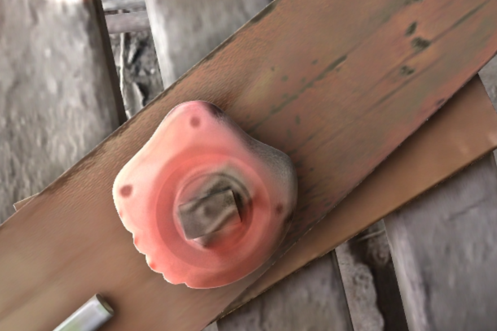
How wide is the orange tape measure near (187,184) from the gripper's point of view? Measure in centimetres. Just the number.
7.1
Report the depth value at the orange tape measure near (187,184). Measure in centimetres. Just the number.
19.3
